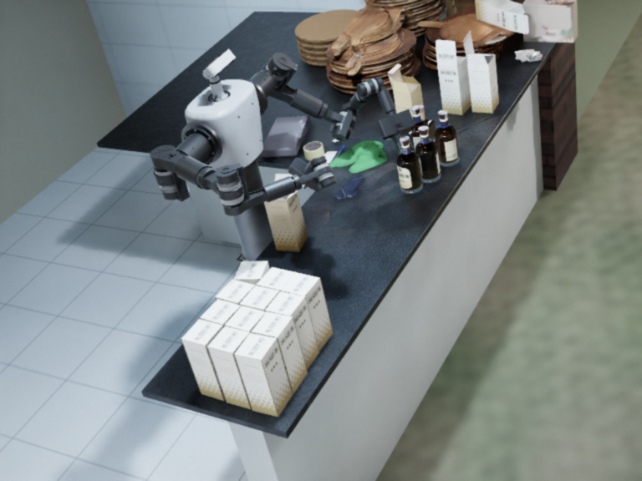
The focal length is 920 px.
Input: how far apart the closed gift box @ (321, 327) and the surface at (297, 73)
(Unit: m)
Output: 2.25 m
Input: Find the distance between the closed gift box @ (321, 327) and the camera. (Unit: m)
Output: 3.13 m
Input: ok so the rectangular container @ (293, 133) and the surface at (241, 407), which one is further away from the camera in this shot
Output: the rectangular container @ (293, 133)
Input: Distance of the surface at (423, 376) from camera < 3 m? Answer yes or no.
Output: no
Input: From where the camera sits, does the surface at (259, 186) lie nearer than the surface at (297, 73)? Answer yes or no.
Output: yes
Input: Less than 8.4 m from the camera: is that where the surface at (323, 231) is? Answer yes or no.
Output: yes
